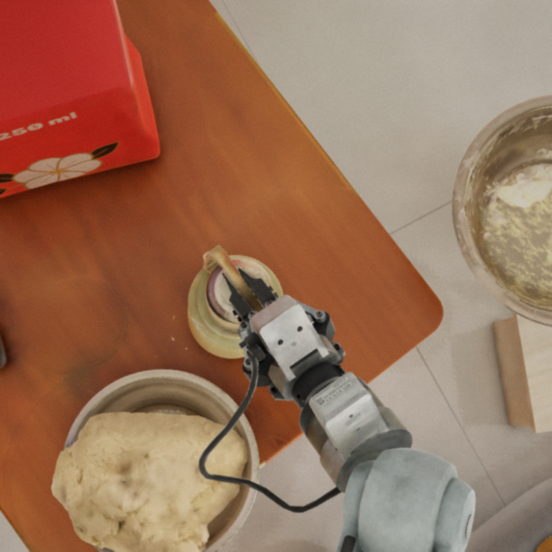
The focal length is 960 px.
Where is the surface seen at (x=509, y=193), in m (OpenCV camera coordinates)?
(0.280, -0.099, 1.149)

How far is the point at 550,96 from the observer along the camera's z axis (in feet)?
3.559

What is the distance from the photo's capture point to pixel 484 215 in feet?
3.751

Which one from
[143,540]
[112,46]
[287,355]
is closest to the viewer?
[287,355]

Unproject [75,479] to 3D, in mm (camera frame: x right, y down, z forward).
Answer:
(-208, 210, 992)

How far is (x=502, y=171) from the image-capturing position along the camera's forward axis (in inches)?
45.27

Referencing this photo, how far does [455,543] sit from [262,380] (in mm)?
232

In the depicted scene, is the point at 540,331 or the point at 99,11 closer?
the point at 99,11

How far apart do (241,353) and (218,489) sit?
15.2 cm

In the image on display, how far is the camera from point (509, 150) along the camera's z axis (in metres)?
1.137

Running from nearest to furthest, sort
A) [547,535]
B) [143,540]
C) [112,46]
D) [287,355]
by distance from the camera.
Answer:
[287,355] → [112,46] → [143,540] → [547,535]

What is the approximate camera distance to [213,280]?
3.171 ft

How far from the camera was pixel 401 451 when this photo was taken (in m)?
0.756

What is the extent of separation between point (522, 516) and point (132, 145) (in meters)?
0.780

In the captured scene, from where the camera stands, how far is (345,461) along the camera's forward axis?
0.765 metres

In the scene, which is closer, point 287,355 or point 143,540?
point 287,355

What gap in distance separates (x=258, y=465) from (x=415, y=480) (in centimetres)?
37.1

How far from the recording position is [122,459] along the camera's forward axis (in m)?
1.015

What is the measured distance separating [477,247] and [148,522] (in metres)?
0.484

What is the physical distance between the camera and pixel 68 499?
0.988 m

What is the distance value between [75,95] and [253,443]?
0.424 metres

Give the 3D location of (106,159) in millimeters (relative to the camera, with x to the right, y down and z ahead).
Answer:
(-196, -135, 1112)

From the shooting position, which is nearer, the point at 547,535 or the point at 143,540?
the point at 143,540
